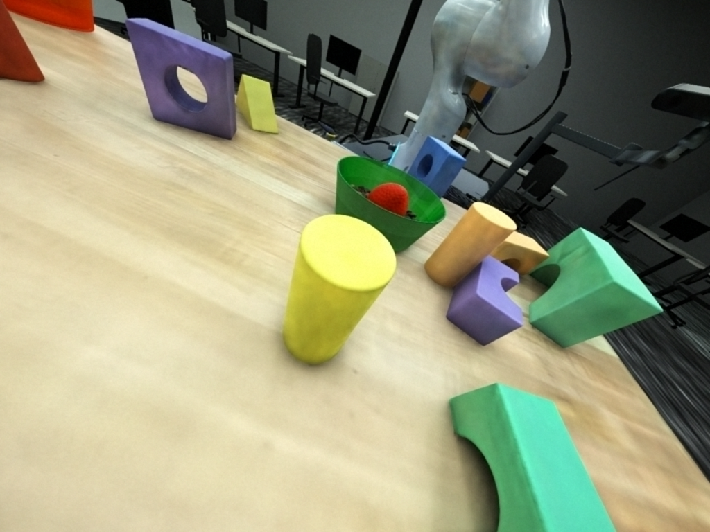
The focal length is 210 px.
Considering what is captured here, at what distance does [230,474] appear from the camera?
0.262 feet

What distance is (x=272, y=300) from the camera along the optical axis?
13.4 cm

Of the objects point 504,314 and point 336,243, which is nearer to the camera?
point 336,243

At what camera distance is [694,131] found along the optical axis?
0.344 m

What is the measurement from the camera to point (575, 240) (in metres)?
0.257

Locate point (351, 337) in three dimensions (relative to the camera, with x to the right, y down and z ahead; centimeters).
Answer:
(-0.2, 4.7, 13.6)

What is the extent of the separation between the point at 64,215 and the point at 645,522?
39.4 cm

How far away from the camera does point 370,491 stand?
90mm

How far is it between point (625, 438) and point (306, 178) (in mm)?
379

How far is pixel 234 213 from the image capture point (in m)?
0.175

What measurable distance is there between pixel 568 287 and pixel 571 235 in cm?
11.9

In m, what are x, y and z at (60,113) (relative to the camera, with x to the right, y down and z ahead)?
(-0.261, -0.135, 0.182)

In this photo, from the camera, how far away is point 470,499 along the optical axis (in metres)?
0.101

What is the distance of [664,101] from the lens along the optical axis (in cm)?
35.8

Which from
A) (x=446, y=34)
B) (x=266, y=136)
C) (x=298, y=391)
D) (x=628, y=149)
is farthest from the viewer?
(x=628, y=149)

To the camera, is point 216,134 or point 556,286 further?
point 216,134

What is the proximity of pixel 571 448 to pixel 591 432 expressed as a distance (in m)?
0.104
